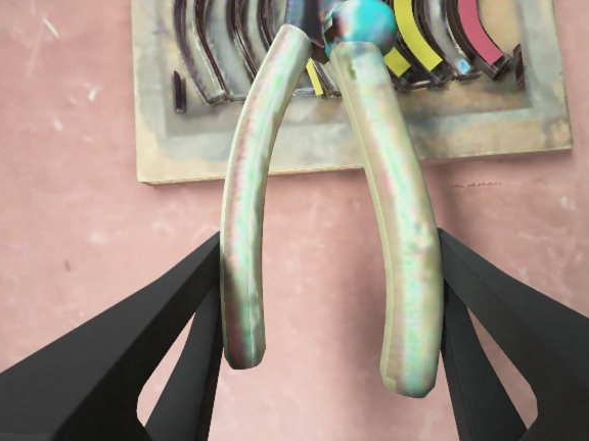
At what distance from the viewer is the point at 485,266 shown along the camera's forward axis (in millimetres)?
85

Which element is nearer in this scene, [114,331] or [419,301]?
[114,331]

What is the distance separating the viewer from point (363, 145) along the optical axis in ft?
0.35

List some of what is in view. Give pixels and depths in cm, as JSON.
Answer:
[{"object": "curved pinkish-red strip", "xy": [471, 31], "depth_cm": 19.0}, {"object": "pliers", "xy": [392, 181], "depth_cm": 10.2}]

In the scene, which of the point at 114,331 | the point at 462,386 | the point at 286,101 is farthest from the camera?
the point at 286,101

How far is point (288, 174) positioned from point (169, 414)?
13.5cm

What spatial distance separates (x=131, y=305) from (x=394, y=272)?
6.4cm

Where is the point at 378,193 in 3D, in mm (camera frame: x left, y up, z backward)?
(-24, 8, -105)

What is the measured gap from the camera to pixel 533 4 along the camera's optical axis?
0.646 ft

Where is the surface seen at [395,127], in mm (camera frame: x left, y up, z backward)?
(-28, 26, -103)

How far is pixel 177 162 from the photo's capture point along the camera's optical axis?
20.3 cm

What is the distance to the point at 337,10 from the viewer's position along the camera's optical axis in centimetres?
10.8

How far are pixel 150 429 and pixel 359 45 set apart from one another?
114 mm

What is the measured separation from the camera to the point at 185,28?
20.9 cm

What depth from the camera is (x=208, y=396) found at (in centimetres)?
10.1

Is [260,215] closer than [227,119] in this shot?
Yes

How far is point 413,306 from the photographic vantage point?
0.10 metres

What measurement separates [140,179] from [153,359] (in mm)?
150
